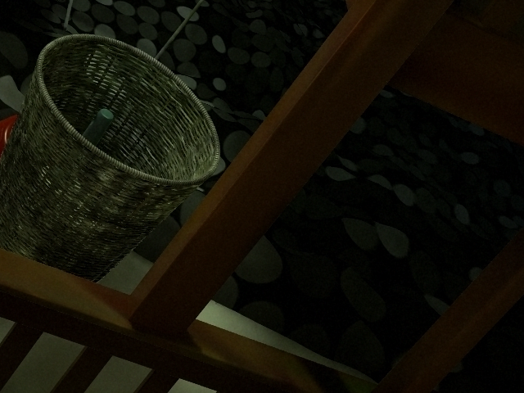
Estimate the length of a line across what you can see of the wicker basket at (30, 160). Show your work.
Physical span ≈ 25.3 cm
Opposite edges: (13, 126), (190, 194)
Span in the image = √((190 − 13)² + (194 − 126)²) = 190 px
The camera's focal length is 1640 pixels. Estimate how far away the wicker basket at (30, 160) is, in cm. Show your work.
Distance = focal length × physical span / span in the image = 1640 × 25.3 / 190 = 218.4 cm
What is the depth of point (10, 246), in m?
2.210
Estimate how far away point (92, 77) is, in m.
2.290
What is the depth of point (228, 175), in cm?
194.2
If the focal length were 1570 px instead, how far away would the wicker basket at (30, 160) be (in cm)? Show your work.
Distance = focal length × physical span / span in the image = 1570 × 25.3 / 190 = 209.1 cm
